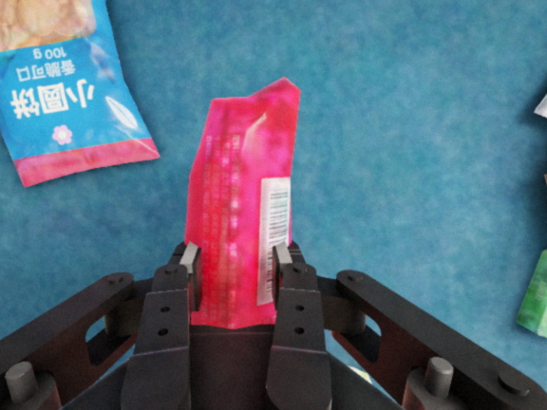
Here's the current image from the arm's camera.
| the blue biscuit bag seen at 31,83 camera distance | 21 cm |
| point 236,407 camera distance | 6 cm |
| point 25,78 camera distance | 21 cm |
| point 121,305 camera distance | 10 cm |
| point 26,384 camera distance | 6 cm |
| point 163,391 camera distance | 5 cm |
